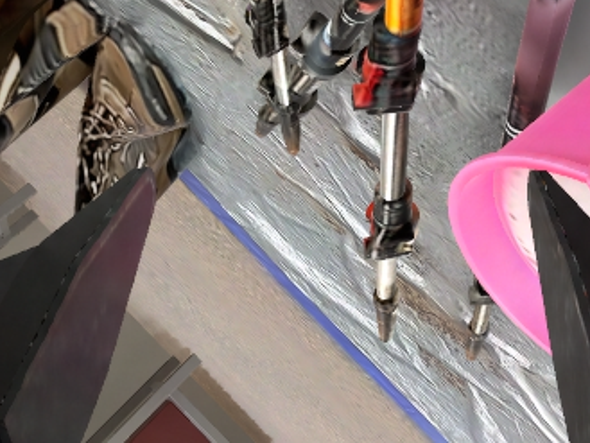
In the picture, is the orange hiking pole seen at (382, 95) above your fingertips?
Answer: yes
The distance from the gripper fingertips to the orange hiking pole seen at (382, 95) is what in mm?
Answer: about 244 mm
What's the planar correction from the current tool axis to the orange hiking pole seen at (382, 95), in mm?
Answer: right by 4 mm, then down by 106 mm
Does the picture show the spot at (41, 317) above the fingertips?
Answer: no
